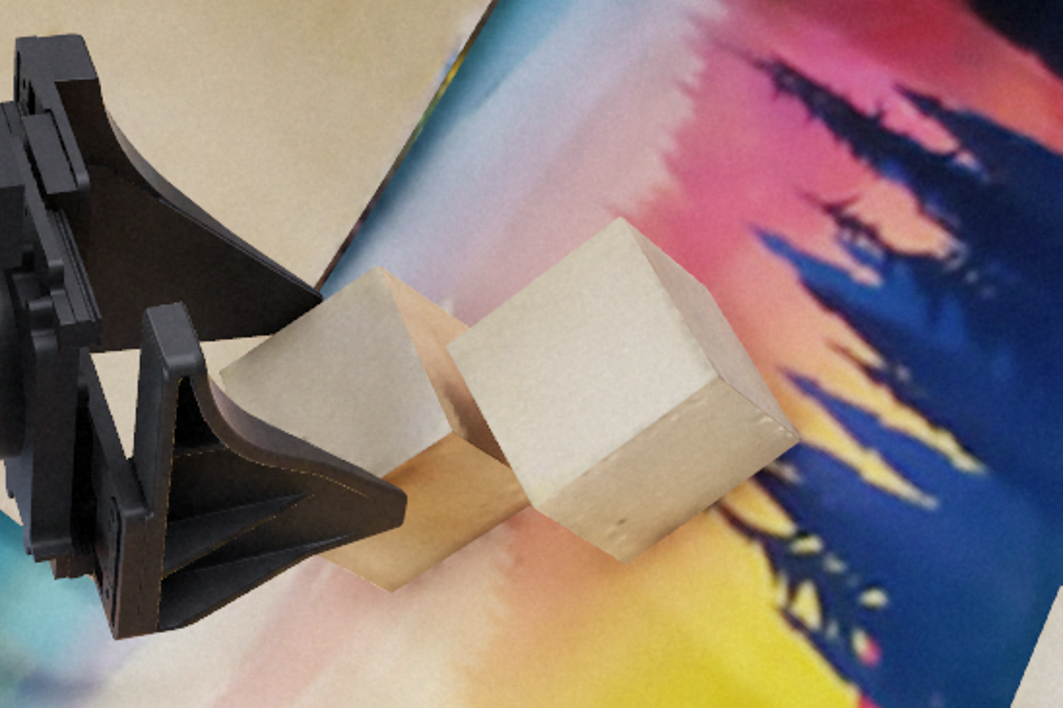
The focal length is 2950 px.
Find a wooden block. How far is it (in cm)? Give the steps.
Location: (579, 402)
Endpoints: (535, 279), (701, 511)
Size in pixels = √((701 - 535)² + (511 - 279)²) = 285 px
Real size ≈ 8.0 cm
Distance from the camera = focal length · real size / size in pixels = 2950 · 8.0 / 285 = 82.8 cm
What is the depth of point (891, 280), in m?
0.810
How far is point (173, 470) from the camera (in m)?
0.731
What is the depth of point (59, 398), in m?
0.711
